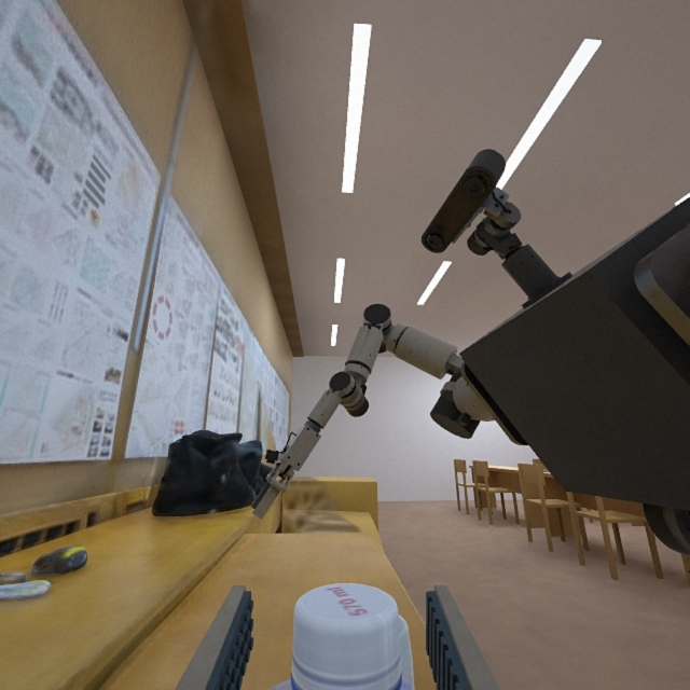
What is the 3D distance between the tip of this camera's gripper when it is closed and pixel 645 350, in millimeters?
344

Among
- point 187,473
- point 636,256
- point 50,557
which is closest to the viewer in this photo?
point 636,256

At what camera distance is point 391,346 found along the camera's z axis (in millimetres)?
941

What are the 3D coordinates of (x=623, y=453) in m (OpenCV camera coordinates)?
(0.319, 0.124, 0.396)

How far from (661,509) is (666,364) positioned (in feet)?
0.94

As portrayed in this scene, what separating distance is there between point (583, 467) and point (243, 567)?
80.9cm

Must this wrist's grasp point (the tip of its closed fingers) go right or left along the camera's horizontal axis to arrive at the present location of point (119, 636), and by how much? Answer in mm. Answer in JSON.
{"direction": "left", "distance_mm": 286}

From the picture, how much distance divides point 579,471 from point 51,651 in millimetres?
701

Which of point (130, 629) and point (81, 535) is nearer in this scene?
point (130, 629)

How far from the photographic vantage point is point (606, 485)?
17.73 inches

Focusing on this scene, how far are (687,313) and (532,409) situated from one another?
0.26 meters

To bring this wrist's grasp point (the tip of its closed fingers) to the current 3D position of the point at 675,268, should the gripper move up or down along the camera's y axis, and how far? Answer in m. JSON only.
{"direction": "up", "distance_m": 0.150}

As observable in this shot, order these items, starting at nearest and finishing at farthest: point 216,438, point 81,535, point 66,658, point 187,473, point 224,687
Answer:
1. point 224,687
2. point 66,658
3. point 81,535
4. point 187,473
5. point 216,438

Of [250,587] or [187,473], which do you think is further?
[187,473]

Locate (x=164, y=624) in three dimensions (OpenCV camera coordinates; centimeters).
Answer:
(-30.6, 47.4, 58.6)

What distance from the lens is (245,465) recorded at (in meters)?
1.47

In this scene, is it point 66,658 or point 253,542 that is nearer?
point 66,658

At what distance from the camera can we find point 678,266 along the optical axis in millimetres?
281

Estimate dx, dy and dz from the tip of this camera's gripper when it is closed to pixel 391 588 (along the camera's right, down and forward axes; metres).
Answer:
(0.102, 0.430, 0.622)

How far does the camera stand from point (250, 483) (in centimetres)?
149.0

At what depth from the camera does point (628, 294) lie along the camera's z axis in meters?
0.32

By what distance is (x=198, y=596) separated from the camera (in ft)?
2.29

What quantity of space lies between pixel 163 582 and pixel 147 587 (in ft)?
0.09

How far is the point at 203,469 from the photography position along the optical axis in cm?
126.6

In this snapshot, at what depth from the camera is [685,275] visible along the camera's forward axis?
27.9 cm

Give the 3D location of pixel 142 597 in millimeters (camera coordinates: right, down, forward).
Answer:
(-324, 406, 556)

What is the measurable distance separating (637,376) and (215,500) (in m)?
1.36
